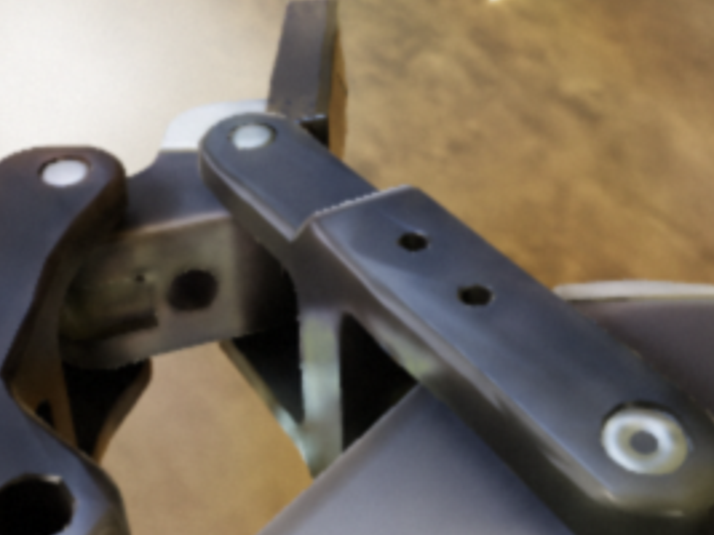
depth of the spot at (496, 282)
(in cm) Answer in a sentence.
It's 9.1 cm away.
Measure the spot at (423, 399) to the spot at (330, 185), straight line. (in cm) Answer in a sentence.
My estimate is 2.7 cm.
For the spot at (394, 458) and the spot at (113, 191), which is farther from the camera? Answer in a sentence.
The more distant is the spot at (113, 191).
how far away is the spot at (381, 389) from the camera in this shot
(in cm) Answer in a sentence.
The camera is 10.7 cm from the spot at (381, 389).
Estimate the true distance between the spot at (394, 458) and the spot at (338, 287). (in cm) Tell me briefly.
1.7 cm
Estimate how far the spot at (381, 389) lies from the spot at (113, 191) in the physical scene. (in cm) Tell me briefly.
Around 3.2 cm, point to point.
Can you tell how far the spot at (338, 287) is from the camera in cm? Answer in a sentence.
Its depth is about 9.8 cm.
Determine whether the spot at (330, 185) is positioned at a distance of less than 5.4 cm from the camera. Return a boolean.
false
